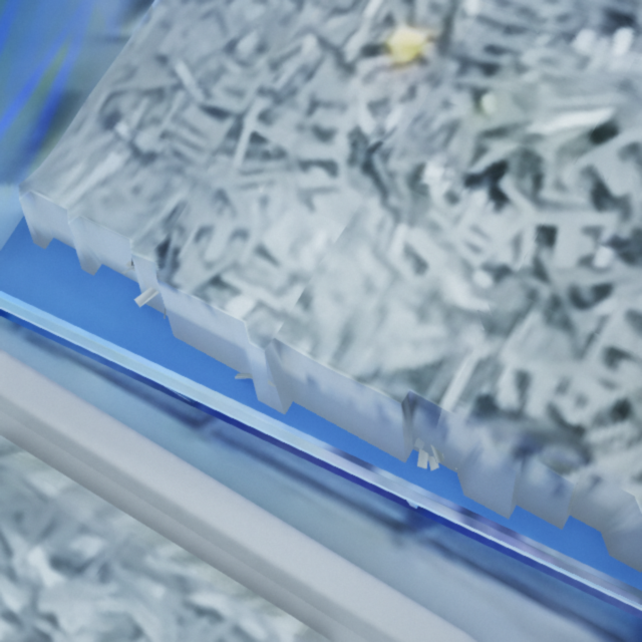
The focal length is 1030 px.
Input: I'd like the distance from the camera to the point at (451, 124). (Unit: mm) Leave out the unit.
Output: 308
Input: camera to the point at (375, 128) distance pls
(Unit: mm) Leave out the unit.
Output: 315
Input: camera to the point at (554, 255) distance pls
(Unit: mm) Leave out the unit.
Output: 293
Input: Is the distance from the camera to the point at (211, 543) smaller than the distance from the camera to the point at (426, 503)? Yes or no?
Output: no
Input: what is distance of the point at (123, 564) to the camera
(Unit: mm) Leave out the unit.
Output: 301
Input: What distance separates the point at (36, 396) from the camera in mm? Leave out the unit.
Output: 310
